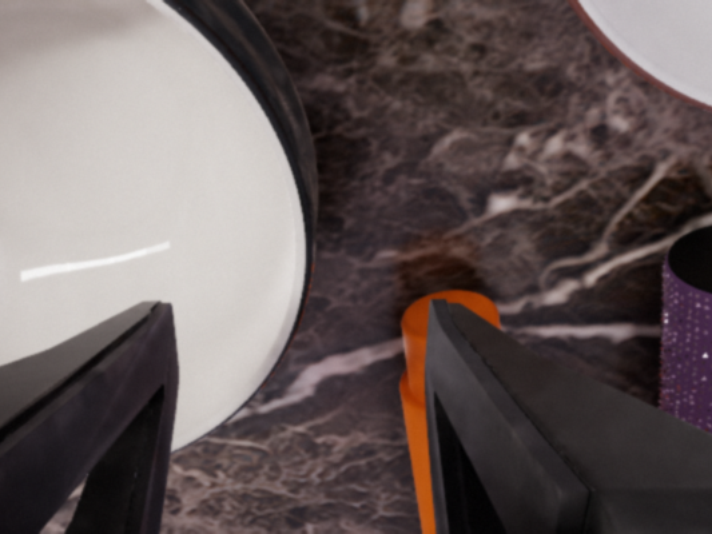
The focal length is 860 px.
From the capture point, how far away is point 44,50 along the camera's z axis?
18.4 centimetres

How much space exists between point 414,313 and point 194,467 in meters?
0.092

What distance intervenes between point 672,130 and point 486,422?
14.4 centimetres

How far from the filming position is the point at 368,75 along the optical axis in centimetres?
19.9

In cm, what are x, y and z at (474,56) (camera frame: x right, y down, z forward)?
(2.7, -4.8, 19.8)

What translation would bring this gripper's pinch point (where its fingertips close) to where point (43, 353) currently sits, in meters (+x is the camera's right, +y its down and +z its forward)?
(-0.029, -0.002, -0.037)

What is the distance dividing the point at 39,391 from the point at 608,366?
19.3cm

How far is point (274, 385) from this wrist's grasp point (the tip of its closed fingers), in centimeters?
11.1

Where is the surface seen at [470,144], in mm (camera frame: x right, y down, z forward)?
(28, -30, 209)

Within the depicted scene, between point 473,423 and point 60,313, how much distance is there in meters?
0.138

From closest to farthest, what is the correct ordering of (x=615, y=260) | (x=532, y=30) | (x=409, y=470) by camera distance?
(x=532, y=30)
(x=615, y=260)
(x=409, y=470)

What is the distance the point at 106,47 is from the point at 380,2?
0.198ft

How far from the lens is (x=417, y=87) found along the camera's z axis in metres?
0.201

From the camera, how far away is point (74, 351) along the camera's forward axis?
0.334 ft

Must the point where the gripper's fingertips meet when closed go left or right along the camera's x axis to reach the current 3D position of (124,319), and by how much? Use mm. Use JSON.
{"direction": "left", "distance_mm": 24}

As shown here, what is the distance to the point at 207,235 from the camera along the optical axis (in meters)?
0.200

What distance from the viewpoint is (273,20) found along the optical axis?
0.628 feet

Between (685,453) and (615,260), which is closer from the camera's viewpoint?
(685,453)

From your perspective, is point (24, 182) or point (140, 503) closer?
point (140, 503)

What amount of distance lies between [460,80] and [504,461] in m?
0.135

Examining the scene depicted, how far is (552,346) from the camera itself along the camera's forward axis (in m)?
0.243

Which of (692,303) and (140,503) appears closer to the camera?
(140,503)

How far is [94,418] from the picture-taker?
94 mm

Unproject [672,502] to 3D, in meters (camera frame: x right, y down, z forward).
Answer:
(0.023, 0.017, 0.062)

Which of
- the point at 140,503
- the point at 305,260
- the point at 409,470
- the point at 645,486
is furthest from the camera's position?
the point at 409,470

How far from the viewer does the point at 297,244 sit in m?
0.149

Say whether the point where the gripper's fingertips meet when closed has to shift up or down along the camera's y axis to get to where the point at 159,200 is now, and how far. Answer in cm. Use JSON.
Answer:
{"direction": "up", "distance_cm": 2.8}
